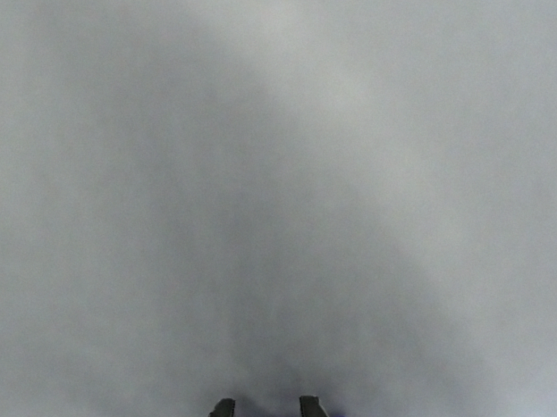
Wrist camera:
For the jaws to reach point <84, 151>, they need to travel 4.4 centimetres left, 7.2 centimetres up and 1.0 centimetres forward.
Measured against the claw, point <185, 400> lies left.
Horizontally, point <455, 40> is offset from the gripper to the right.
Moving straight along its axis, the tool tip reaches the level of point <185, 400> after 0.7 centimetres.
